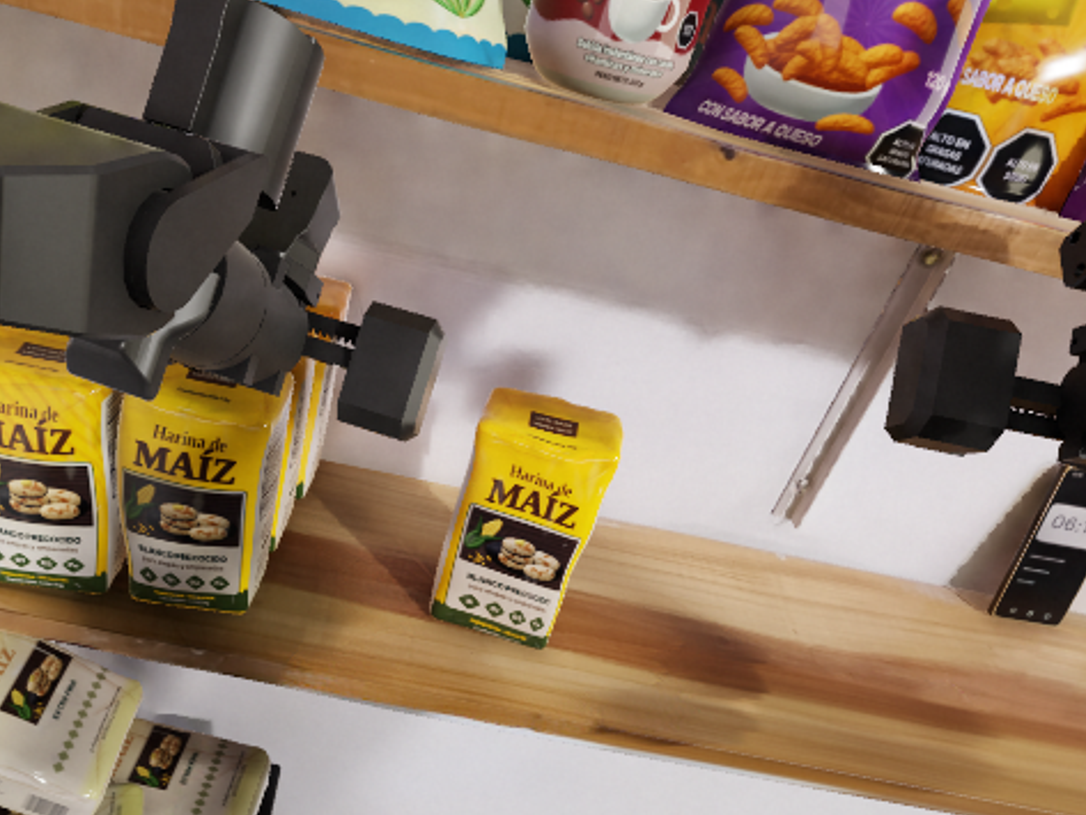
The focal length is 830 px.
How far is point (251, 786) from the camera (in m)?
0.771
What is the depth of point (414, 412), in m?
0.400
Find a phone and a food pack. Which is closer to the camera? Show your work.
Phone: pixel (1064, 519), depth ~ 80.1 cm
Food pack: pixel (526, 538), depth ~ 61.9 cm
Depths: 61.9 < 80.1
Closer: food pack
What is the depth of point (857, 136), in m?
0.427
